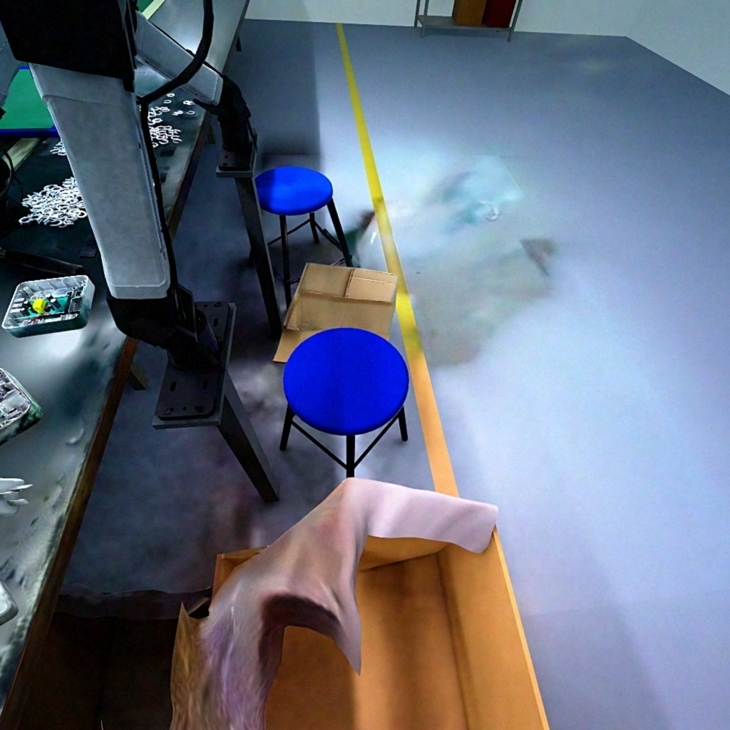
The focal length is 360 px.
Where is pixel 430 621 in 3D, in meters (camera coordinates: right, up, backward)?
(0.119, -0.467, -0.659)

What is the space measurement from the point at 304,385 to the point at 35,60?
0.653 m

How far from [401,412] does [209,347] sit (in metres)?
0.646

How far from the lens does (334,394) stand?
820 millimetres

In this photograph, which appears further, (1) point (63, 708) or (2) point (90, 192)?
(1) point (63, 708)

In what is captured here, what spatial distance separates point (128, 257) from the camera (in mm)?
343

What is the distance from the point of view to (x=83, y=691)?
0.755 meters

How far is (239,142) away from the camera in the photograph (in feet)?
2.731

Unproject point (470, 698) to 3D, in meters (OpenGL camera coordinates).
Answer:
(0.165, -0.519, -0.562)

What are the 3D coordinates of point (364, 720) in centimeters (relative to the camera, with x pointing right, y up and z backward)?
(-0.1, -56.8, -57.8)

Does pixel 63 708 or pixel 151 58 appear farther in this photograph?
pixel 63 708

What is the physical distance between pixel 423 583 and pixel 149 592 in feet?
1.587

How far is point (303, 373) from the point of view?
2.774 ft

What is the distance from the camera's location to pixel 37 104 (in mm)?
916

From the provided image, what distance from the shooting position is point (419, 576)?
0.699 meters

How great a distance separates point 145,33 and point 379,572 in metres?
1.001

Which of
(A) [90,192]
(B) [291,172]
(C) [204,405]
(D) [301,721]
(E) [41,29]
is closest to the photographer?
(E) [41,29]

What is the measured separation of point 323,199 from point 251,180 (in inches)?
15.94

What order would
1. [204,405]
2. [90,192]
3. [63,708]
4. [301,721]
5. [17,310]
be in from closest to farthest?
[90,192] < [204,405] < [17,310] < [301,721] < [63,708]

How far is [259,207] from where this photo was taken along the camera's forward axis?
997 millimetres

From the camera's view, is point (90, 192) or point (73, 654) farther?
point (73, 654)

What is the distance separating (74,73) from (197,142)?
0.790 metres

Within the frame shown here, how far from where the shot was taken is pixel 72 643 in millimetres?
739
